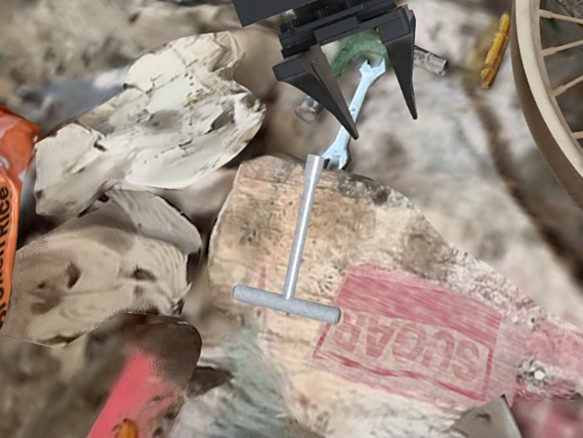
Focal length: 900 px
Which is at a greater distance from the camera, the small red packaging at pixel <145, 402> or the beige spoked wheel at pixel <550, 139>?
small red packaging

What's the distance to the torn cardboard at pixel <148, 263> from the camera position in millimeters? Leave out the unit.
853

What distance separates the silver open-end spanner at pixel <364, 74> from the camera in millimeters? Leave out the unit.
886

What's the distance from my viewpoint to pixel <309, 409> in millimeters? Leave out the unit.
811

